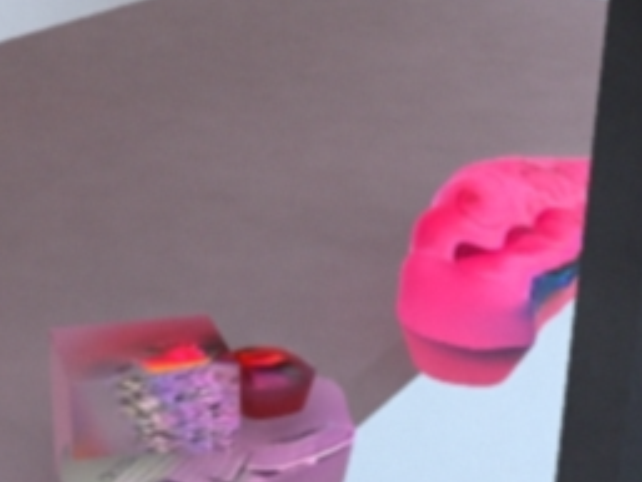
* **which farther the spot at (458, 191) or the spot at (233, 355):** the spot at (458, 191)
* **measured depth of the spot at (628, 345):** 47.2 centimeters
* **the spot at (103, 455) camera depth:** 46.7 centimeters
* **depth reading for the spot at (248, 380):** 47.5 centimeters
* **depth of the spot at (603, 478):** 49.5 centimeters
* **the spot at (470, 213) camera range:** 61.9 centimeters
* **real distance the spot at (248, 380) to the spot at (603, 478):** 12.0 centimeters
